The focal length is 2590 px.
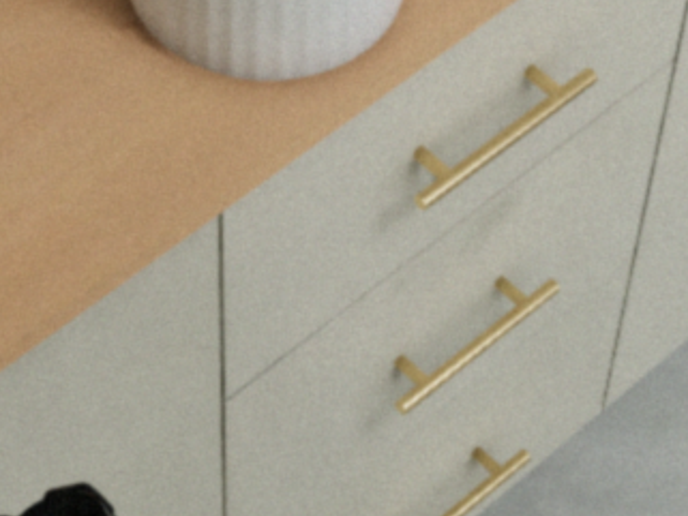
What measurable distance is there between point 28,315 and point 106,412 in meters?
0.168

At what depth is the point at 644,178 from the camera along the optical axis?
1823mm

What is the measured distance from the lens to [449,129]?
1.541m

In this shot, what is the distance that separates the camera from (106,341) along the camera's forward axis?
139.7cm

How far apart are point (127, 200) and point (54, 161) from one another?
0.150ft

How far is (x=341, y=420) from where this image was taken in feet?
5.586

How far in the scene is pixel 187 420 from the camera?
1533mm

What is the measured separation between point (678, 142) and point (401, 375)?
0.273m

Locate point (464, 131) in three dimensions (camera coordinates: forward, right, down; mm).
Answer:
(1558, 72, -76)

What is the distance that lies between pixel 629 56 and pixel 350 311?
251 mm

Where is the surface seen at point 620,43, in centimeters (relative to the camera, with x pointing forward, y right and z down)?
(164.4, 17.6, -13.6)

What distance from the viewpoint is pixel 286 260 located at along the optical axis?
1493 millimetres

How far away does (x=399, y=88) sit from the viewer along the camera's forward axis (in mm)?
1461

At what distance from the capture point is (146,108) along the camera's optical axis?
137.5 cm
